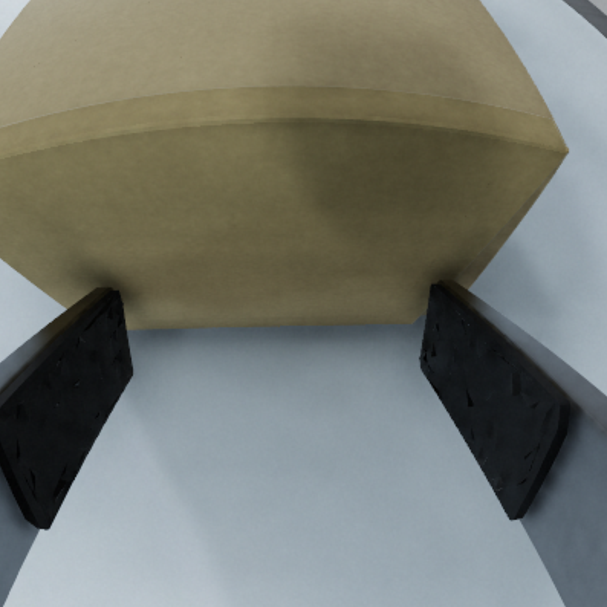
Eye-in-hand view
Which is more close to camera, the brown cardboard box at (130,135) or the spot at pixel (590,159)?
the brown cardboard box at (130,135)
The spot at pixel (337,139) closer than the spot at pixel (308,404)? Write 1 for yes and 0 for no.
1
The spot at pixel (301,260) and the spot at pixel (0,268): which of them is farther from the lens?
the spot at pixel (0,268)
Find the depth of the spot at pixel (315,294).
97 mm
